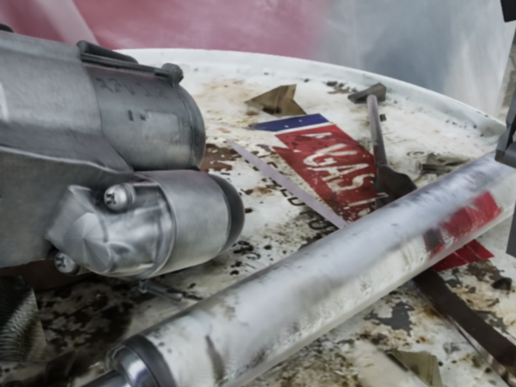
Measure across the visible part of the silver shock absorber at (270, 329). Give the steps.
Real size ≈ 3.9 cm
Opposite edges: (244, 278), (285, 358)
Size in the image = sqrt((285 - 244)^2 + (358 - 278)^2) = 90 px
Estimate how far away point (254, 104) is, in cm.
56.7
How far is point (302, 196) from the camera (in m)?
0.431
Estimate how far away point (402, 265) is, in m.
0.325
